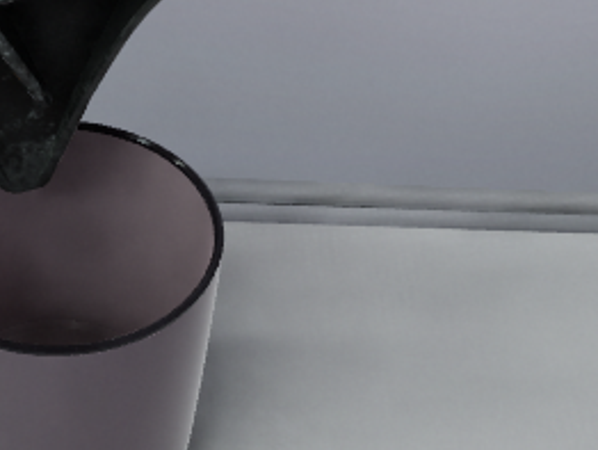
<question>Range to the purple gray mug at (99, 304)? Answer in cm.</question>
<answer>43.5 cm</answer>
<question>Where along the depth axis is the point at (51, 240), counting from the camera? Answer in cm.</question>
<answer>41.7 cm</answer>
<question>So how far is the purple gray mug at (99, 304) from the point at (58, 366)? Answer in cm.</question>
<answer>10.7 cm</answer>
